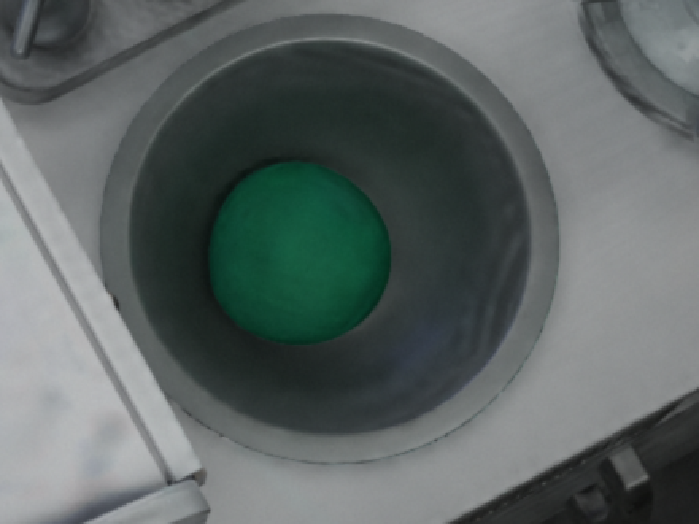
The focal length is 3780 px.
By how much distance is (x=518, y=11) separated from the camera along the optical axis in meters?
1.388

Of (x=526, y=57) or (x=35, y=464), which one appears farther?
(x=526, y=57)

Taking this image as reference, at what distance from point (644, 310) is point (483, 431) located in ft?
0.242

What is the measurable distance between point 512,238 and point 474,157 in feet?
0.115

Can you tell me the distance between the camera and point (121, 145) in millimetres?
1363

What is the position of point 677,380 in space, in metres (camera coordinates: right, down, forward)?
(0.118, 0.043, 1.364)

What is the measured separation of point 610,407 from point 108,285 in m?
0.185

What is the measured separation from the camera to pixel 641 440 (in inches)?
58.64

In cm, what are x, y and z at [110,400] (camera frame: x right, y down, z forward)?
(-6.1, 3.5, 96.2)

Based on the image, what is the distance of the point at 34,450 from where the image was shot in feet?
3.141

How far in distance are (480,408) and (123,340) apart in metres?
0.405

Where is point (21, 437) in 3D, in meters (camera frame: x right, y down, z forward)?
(-0.083, 0.044, 0.958)

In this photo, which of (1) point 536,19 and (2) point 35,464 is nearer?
(2) point 35,464

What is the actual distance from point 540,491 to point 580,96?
0.556 feet

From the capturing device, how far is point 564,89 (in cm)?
138.3

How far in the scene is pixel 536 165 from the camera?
1373 millimetres

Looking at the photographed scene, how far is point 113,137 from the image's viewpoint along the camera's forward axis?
4.484ft

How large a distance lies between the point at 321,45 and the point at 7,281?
1.405ft

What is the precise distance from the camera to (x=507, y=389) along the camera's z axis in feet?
4.456

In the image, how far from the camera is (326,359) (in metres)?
1.414
